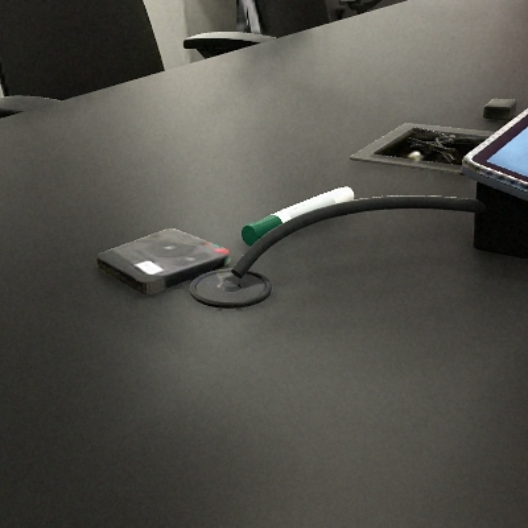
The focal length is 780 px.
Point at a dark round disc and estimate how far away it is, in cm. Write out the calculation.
Location: (248, 291)
Edges: (190, 288), (271, 288)
Span in pixels = 271 - 190 = 81 px
Actual span ≈ 6.0 cm
Distance = focal length · actual span / span in pixels = 780 · 6.0 / 81 = 57.8 cm
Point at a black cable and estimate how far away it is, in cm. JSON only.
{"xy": [453, 201], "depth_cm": 60.4}
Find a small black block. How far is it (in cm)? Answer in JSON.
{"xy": [498, 108], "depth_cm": 95.2}
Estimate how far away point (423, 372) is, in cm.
46.3
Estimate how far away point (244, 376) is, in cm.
47.1
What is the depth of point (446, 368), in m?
0.465
